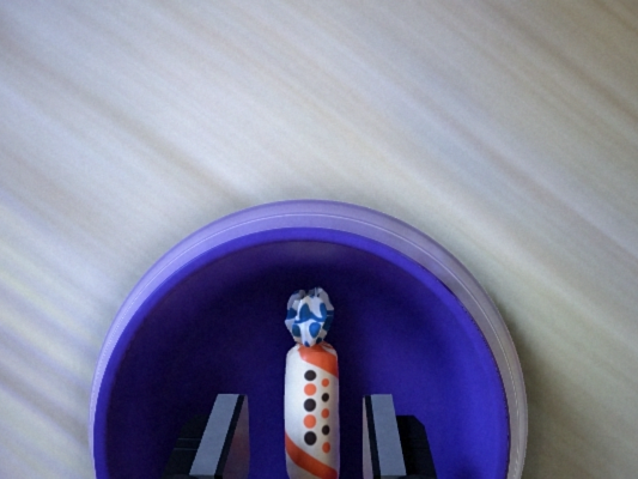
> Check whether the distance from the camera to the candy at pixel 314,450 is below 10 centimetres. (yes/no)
No
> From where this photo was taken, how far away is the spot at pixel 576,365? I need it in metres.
0.218
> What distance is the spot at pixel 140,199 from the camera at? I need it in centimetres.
22.6
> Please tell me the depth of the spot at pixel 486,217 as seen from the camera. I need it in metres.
0.222
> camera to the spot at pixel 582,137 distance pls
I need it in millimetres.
224
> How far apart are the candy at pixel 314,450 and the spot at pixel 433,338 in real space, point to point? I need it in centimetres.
4.4
